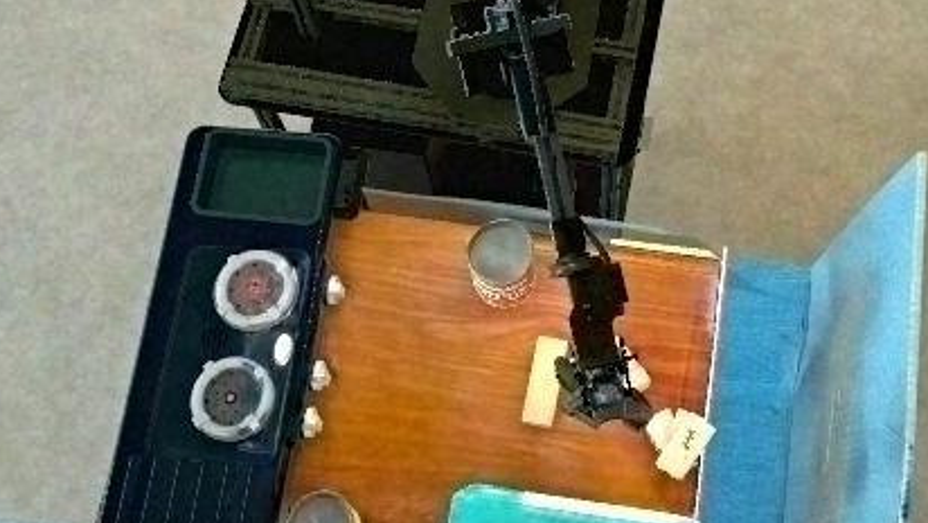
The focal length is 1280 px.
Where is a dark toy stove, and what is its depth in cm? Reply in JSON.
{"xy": [201, 476], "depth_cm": 124.7}
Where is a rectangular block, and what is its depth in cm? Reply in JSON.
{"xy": [546, 377], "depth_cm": 130.7}
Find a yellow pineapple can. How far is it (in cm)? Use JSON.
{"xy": [327, 515], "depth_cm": 122.5}
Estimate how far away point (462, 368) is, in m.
1.329
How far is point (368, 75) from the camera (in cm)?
151.2
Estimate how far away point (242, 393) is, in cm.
128.0
